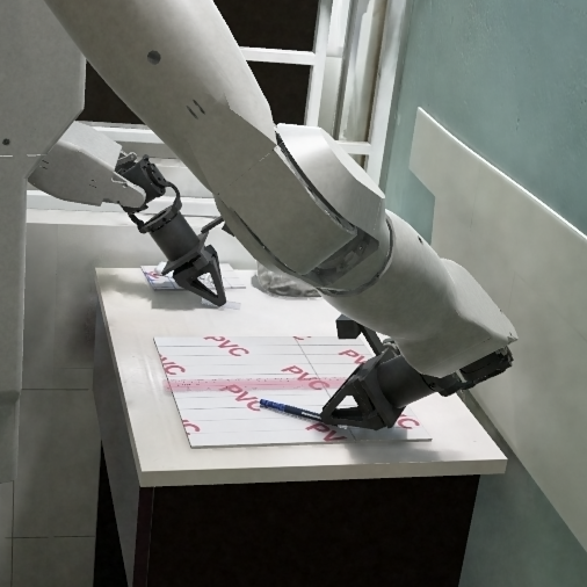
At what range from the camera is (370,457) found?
52.50 inches

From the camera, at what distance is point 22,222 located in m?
1.223

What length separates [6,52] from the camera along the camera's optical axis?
1.144m

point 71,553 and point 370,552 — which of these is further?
point 71,553

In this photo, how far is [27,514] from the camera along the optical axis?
1.986 meters

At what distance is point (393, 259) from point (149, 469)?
0.424m

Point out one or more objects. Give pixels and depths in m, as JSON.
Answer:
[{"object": "pink plastic ruler", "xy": [225, 385], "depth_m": 1.449}]

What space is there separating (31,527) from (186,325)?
61.1 cm

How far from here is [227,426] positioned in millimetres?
1354

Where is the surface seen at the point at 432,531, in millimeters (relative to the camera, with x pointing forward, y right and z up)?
(1426, 176, -303)

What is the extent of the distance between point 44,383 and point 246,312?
1.380 ft

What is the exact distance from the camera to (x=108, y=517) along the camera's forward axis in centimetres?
193.8

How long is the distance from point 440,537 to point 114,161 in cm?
68.9

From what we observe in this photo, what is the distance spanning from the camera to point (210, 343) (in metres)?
1.567

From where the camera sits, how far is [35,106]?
1179mm

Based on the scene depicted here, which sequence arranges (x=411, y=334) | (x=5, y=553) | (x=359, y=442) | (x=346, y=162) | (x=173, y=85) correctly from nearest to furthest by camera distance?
(x=173, y=85) < (x=346, y=162) < (x=411, y=334) < (x=359, y=442) < (x=5, y=553)

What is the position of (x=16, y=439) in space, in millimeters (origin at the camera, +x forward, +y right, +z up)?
(1338, -333, -175)

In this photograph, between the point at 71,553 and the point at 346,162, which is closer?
the point at 346,162
